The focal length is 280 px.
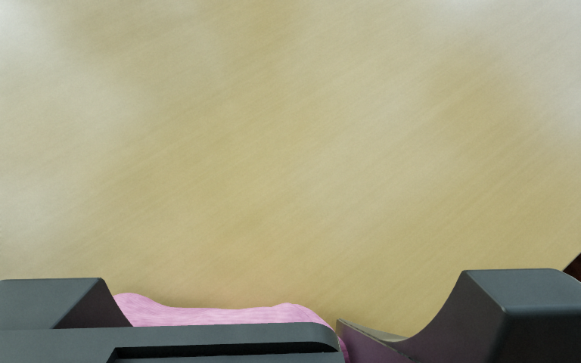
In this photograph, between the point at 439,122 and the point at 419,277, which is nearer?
the point at 419,277

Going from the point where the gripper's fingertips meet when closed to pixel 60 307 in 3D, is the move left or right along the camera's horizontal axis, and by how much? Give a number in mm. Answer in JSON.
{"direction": "left", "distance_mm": 30}

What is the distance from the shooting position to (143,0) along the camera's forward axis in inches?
8.36

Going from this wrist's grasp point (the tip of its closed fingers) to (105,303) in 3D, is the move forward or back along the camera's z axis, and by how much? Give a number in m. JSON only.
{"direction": "back", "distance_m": 0.098}

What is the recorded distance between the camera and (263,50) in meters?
0.21

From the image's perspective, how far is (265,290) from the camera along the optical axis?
16.4 cm

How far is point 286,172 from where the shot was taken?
18.4 centimetres

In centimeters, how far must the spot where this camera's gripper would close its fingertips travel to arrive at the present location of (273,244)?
4.6

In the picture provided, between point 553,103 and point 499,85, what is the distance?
4.3cm

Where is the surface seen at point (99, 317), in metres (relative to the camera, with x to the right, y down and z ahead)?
(-0.033, 0.024, 0.048)

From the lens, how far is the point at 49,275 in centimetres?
15.8

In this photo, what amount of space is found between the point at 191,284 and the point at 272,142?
0.335ft

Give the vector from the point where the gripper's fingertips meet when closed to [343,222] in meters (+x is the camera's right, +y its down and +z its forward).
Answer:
(0.039, -0.051, 0.030)

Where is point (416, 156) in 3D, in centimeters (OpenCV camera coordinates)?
(8.8, -1.7, 19.3)

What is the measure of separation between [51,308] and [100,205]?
152 mm

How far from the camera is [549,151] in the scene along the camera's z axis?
20.2 cm

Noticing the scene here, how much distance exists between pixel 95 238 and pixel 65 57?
0.433ft

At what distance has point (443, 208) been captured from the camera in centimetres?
18.5

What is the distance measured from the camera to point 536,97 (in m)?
0.21

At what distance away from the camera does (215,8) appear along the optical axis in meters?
0.21

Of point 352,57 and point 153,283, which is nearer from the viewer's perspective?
point 153,283

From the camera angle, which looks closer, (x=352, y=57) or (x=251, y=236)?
(x=251, y=236)

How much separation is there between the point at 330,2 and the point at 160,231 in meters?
0.21

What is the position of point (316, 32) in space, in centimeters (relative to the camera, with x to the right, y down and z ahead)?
(2.0, -11.6, 21.5)

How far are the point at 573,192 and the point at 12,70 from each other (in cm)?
39.9
